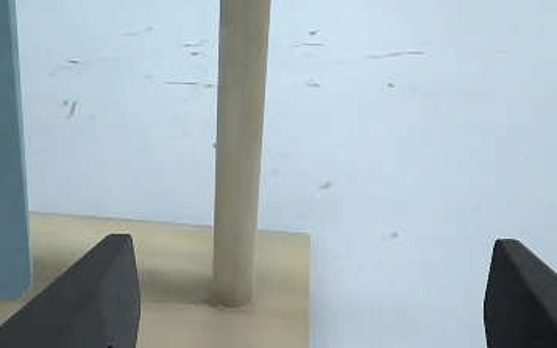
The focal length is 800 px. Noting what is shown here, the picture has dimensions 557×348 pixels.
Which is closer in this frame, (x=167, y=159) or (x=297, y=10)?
(x=167, y=159)

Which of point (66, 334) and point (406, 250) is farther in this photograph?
point (406, 250)

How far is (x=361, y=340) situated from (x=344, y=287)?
29 mm

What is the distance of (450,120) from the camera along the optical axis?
457mm

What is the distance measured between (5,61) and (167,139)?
0.199 metres

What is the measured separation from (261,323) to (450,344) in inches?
3.05

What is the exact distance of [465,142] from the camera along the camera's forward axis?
17.26 inches

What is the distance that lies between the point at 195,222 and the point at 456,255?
0.387ft

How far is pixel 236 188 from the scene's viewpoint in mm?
268

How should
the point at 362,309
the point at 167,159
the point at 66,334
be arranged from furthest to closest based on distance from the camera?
the point at 167,159 > the point at 362,309 > the point at 66,334

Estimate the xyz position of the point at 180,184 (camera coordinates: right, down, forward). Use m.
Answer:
(-0.047, 0.005, 0.387)

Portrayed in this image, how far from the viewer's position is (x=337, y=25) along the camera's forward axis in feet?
1.814

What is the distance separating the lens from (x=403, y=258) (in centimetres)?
35.5

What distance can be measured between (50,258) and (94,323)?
0.230 m

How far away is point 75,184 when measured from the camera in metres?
0.380

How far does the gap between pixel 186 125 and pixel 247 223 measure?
0.536ft

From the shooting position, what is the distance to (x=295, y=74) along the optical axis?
0.489 metres

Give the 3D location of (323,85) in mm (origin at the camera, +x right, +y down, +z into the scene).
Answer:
(27, -54, 480)

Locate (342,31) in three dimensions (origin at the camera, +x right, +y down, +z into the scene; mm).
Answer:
(44, -98, 545)

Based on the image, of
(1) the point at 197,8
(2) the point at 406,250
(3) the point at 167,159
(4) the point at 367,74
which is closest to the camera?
(2) the point at 406,250

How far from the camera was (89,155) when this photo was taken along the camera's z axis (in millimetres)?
401

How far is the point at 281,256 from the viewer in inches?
12.67
